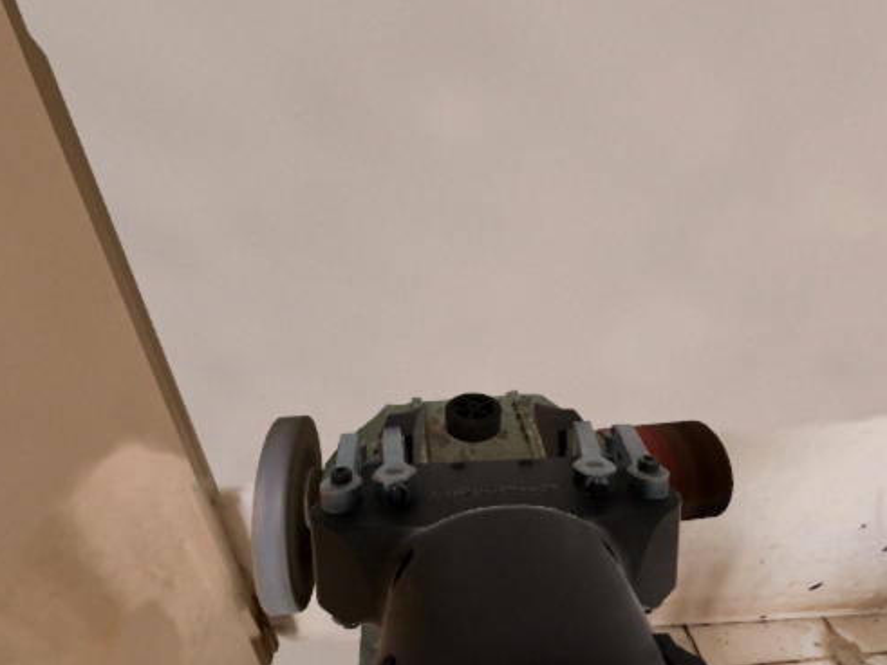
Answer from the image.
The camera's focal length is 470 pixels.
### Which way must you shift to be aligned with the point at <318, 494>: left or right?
Left, no doubt.

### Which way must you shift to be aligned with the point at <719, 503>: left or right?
Right, no doubt.

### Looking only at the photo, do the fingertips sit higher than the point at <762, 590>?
Yep.

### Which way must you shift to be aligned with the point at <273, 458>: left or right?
Left, no doubt.

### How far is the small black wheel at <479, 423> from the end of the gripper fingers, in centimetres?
Looks like 8.6 centimetres.

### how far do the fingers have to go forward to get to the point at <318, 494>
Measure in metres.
About 0.092 metres along the axis.

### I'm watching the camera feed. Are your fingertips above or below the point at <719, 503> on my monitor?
In the frame, the fingertips are above the point at <719, 503>.

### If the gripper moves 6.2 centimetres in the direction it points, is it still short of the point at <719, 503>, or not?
yep

